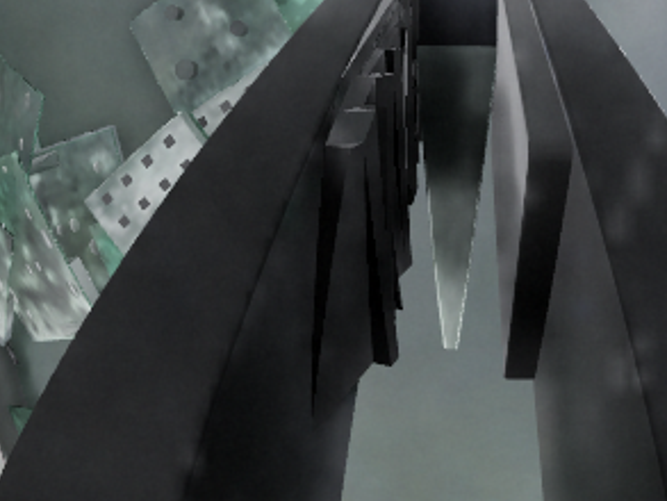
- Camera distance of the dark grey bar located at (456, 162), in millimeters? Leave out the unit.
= 74
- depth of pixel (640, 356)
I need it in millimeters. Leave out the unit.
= 21
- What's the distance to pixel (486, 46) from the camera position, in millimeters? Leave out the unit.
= 71
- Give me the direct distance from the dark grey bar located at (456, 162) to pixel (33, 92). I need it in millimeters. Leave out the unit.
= 183
